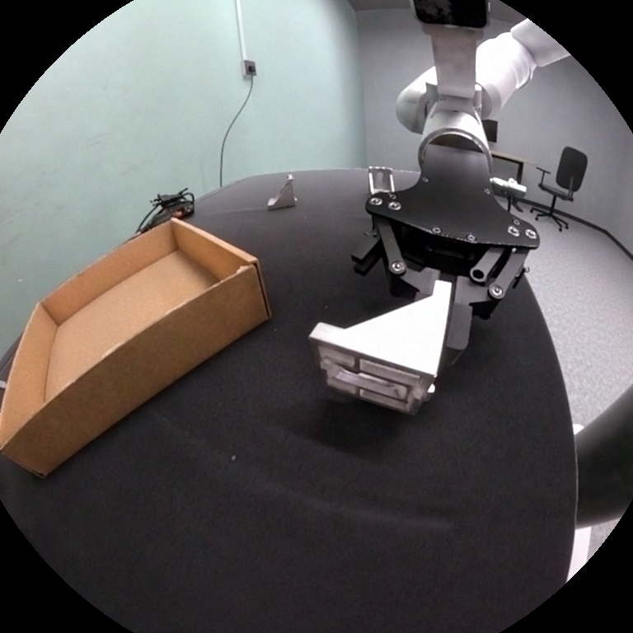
Question: How much depth separates the silver angle bracket located at (368,349) from the brown cardboard box located at (120,303)? (Unit: cm)
Answer: 12.4 centimetres

Question: Estimate how far from the lens the spot at pixel (566,380) is. (Unit: cm)
Answer: 74.8 centimetres

Question: delta depth the spot at pixel (351,172) vs the spot at pixel (118,483)? (Unit: cm)
Answer: 41.4 centimetres

Question: Which one's nearer, the spot at pixel (567,407) or the spot at pixel (86,338)?
Answer: the spot at pixel (567,407)

Question: I'm trying to figure out if the spot at pixel (230,250) or the spot at pixel (388,358) is closer to the camera. Which?
Answer: the spot at pixel (388,358)

